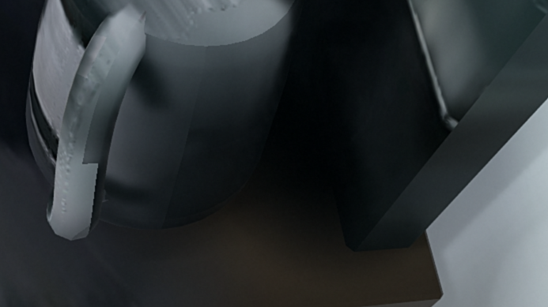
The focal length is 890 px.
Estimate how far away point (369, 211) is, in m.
0.548
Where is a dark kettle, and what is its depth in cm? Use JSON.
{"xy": [149, 2], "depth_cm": 42.3}
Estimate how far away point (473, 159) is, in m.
0.494
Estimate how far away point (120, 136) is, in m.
0.472
